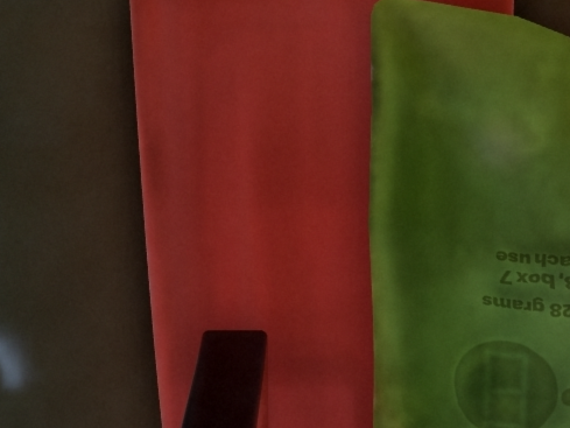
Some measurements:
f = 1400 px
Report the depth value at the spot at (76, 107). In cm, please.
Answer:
18 cm
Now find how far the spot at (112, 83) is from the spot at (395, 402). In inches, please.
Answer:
2 in
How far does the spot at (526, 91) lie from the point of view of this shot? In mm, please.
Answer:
139 mm
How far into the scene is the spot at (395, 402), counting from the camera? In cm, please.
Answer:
15 cm
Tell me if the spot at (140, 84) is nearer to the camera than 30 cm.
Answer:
yes
